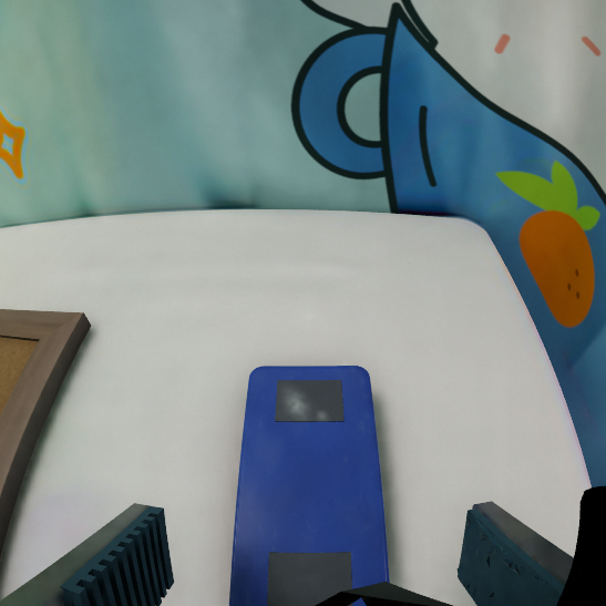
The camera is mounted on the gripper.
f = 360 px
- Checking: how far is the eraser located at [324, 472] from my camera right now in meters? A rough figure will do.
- 0.12 m
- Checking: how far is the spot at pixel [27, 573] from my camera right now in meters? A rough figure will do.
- 0.10 m
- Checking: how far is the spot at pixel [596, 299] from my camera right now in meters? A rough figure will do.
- 0.18 m
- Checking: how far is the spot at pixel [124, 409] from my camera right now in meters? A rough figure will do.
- 0.17 m
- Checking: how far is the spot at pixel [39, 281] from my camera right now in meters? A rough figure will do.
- 0.25 m
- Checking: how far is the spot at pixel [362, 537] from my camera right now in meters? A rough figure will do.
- 0.10 m
